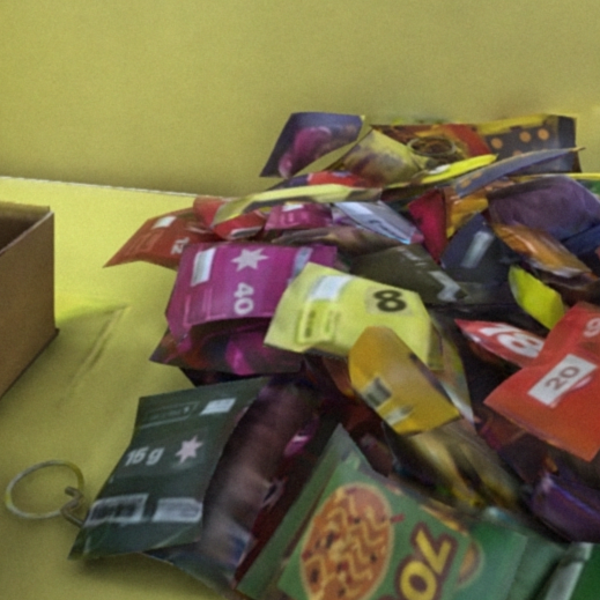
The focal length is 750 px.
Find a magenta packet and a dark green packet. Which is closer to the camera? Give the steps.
Magenta packet: pixel (212, 279), depth: about 26.7 cm
Dark green packet: pixel (170, 471), depth: about 21.2 cm
Comparison: 21.2 < 26.7
Answer: dark green packet
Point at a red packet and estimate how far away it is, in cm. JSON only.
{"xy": [598, 361], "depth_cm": 19.5}
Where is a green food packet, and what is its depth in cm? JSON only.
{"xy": [392, 572], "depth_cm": 17.9}
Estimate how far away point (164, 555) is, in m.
0.200
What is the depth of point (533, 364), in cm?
19.5
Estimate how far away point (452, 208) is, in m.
0.325
